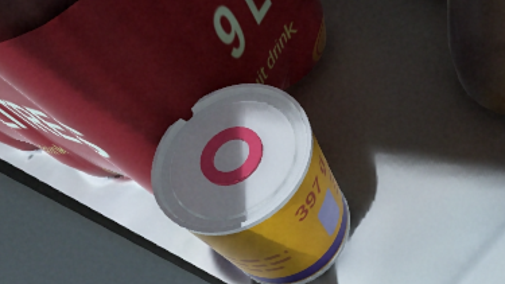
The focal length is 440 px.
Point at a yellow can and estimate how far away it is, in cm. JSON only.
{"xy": [240, 162], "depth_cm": 19.7}
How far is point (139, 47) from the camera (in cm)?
18.3
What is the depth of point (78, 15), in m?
0.162
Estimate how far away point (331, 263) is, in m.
0.249
